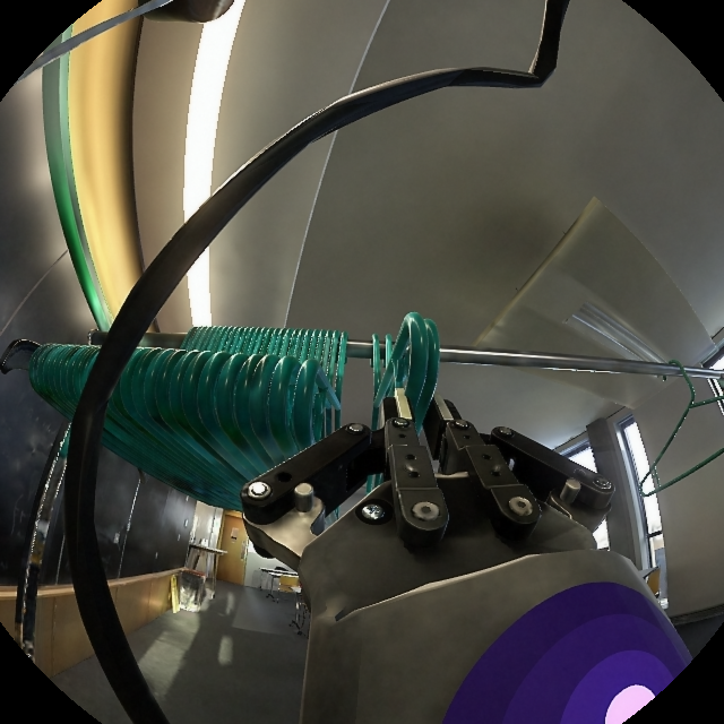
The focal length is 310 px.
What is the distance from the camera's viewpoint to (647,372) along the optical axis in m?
0.400

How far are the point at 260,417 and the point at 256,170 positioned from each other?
11.4cm

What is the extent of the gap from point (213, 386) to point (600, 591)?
155 mm

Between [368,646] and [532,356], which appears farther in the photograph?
[532,356]

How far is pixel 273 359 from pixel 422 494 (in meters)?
0.103

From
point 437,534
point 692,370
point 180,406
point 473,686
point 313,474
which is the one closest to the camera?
point 473,686

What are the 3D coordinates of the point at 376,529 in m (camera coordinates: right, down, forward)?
(0.004, 0.043, 0.070)

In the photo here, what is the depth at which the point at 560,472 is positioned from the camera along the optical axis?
89mm

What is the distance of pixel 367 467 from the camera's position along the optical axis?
0.380 feet

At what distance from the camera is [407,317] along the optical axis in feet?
0.503

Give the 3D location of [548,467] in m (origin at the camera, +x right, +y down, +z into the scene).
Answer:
(0.068, 0.038, 0.093)

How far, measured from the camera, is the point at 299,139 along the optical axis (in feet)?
0.127

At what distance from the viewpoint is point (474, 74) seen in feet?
0.133

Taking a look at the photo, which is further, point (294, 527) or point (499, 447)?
point (499, 447)

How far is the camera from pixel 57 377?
13.5 centimetres

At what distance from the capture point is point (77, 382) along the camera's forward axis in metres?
0.135

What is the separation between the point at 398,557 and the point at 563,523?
5.0cm

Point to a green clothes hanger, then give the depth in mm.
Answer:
(645, 494), 430 mm
